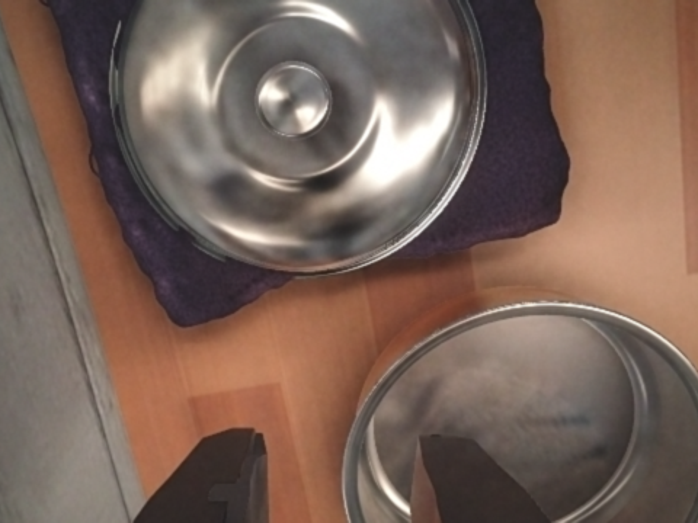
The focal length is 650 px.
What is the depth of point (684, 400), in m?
0.167
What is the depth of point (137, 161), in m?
0.158
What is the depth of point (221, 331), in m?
0.186
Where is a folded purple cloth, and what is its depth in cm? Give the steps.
Location: (499, 173)
Opposite edges: (469, 248), (542, 21)
Size in pixels = √((542 − 469)² + (248 − 21)²) = 238 px
Real size ≈ 5.7 cm
Distance from the camera = focal length × real size ÷ size in pixels = 650 × 5.7 ÷ 238 = 15.6 cm
